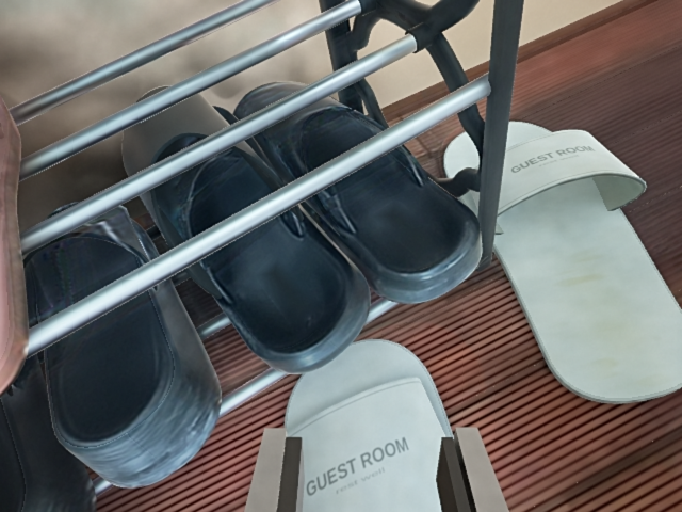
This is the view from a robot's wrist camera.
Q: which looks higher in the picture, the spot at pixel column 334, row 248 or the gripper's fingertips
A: The spot at pixel column 334, row 248.
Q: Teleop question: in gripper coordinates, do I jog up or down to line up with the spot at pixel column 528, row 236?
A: down
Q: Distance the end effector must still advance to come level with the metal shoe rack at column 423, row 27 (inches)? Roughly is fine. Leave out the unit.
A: 10
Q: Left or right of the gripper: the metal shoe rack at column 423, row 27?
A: right
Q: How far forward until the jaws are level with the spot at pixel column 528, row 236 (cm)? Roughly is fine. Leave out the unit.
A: 30
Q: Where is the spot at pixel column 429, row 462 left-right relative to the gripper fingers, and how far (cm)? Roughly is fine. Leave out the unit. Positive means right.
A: +5
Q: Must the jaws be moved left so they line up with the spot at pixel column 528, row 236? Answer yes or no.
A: No.
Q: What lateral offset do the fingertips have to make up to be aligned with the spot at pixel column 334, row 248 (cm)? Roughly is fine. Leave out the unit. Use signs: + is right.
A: -1
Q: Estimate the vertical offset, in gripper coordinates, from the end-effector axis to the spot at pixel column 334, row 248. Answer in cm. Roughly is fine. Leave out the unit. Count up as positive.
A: -8
